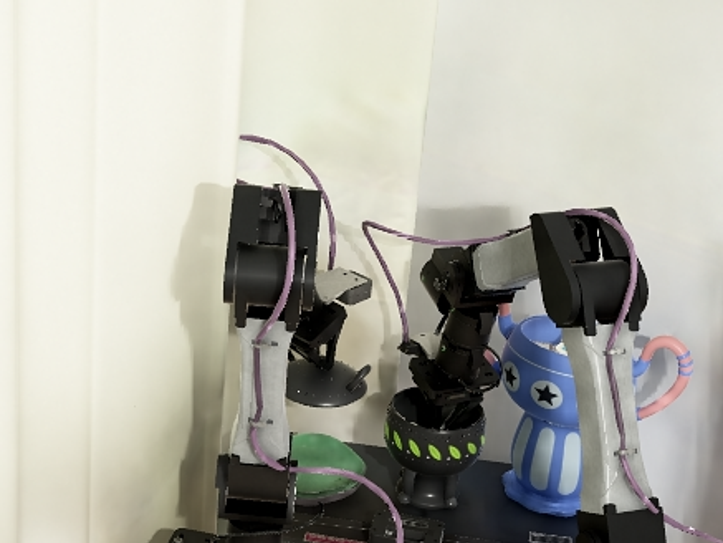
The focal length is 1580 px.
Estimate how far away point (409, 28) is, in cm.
198.5
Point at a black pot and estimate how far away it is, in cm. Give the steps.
Position in the image: (412, 434)
Edges: (385, 439), (474, 462)
Apparent span = √((474 − 385)² + (462 − 439)²) = 92 px
True span ≈ 11.7 cm
Distance = focal length × true span / apparent span = 1580 × 11.7 / 92 = 200.9 cm
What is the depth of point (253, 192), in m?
1.605
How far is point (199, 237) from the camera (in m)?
1.777
